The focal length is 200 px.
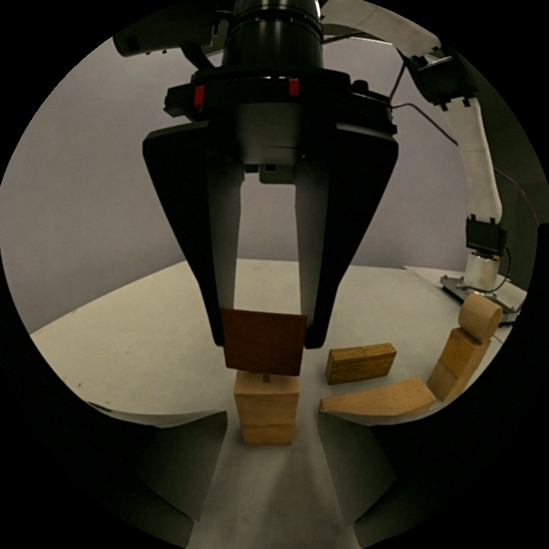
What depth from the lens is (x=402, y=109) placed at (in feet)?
1.269

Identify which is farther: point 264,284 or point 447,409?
point 264,284

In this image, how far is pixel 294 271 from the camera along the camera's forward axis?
0.482m

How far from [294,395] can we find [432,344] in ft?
0.695

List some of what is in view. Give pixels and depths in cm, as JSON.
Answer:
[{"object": "tilted pale wooden cylinder", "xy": [484, 324], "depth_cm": 7.7}, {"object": "wood cube", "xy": [254, 436], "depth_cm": 8.9}, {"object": "dark red block", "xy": [254, 330], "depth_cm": 6.4}]

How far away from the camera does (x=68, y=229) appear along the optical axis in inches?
8.72

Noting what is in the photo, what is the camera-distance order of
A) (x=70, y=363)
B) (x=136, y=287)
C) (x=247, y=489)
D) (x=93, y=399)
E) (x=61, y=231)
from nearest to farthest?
(x=247, y=489) < (x=93, y=399) < (x=70, y=363) < (x=61, y=231) < (x=136, y=287)

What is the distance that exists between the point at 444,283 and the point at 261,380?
0.458 metres

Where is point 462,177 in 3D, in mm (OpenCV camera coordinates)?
(636, -328, 399)

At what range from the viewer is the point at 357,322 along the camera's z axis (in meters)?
0.246

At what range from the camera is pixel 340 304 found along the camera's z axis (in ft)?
0.985

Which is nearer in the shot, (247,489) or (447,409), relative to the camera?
(447,409)

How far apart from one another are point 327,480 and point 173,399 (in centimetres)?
12.8

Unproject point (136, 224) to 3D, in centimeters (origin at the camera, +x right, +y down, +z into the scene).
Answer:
(-35.0, -12.6, 41.1)

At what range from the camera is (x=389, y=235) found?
530 millimetres

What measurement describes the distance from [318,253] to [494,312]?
0.140 metres

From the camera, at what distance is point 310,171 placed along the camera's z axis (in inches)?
2.65

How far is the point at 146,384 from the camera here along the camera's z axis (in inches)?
5.25
